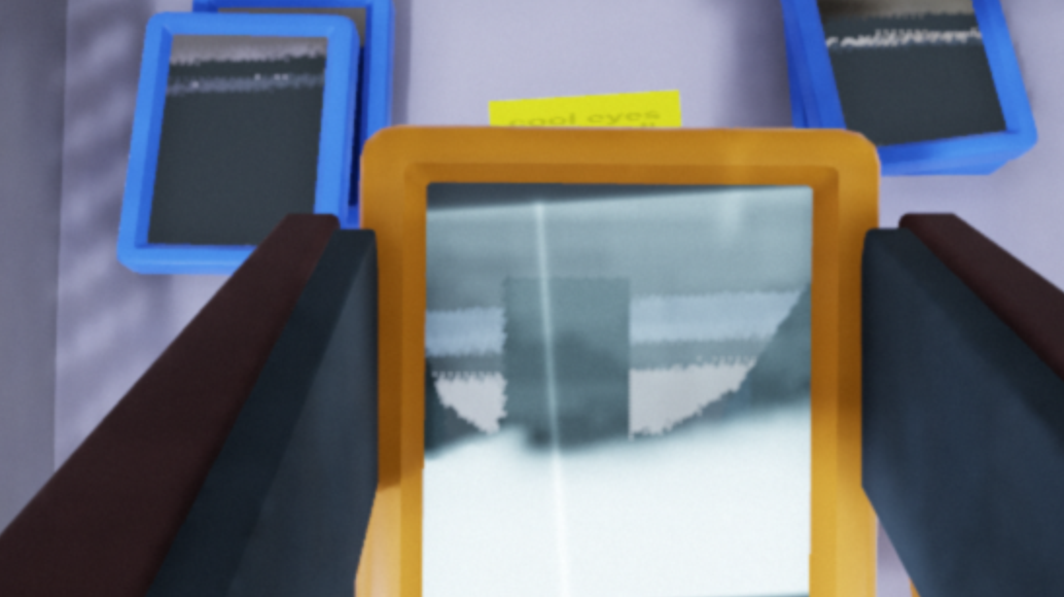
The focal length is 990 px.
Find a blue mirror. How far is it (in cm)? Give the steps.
Position in the image: (261, 117)
Opposite edges: (132, 137), (351, 152)
Span in pixels = √((351 − 132)² + (152 − 137)²) = 220 px
Physical span ≈ 4.2 cm
Depth = focal length × physical span / span in pixels = 990 × 4.2 / 220 = 18.9 cm
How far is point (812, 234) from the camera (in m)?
0.079
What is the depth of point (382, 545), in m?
0.077
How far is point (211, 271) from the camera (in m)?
0.185
